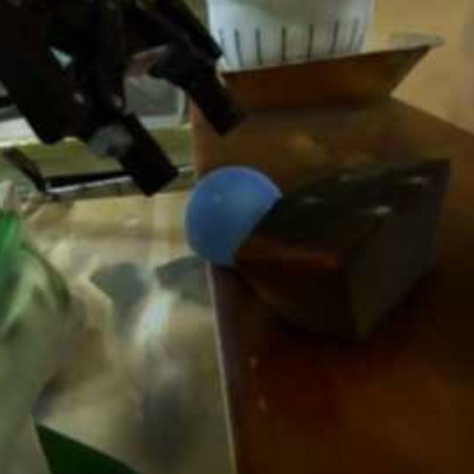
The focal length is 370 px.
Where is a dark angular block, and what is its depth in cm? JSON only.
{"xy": [392, 208], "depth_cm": 14.5}
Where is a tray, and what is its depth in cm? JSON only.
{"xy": [347, 72], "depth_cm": 43.7}
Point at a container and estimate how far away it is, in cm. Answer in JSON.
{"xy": [11, 391], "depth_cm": 8.3}
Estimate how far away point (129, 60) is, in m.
0.193
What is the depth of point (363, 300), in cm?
14.8
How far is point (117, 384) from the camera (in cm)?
32.2
